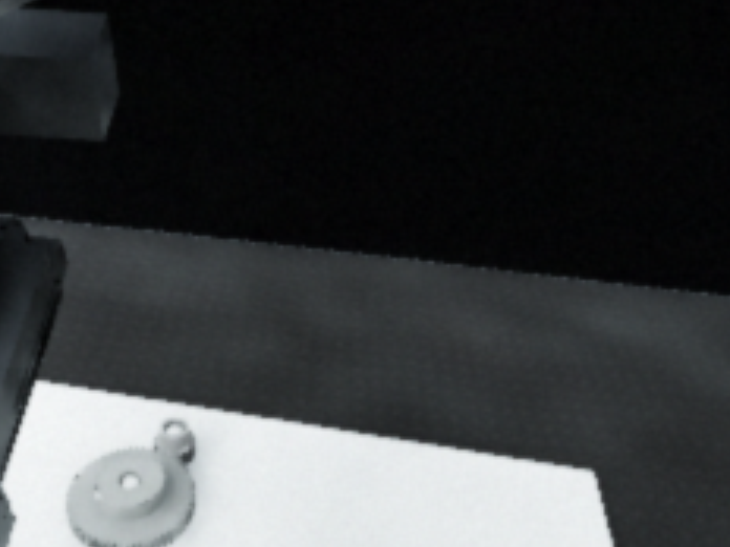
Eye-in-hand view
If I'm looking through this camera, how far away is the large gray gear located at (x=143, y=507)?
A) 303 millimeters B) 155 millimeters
A) 303 millimeters
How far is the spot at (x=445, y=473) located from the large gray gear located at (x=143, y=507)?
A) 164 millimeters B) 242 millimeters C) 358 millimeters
A) 164 millimeters
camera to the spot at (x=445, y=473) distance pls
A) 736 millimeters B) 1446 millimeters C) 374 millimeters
C) 374 millimeters
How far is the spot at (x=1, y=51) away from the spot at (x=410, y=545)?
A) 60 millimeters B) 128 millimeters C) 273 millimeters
C) 273 millimeters
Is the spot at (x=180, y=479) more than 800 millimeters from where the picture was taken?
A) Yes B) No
B) No
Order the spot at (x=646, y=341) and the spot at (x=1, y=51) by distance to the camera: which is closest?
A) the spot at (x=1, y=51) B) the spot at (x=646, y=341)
A) the spot at (x=1, y=51)
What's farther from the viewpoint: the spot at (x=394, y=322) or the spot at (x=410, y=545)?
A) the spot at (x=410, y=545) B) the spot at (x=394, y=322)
B) the spot at (x=394, y=322)
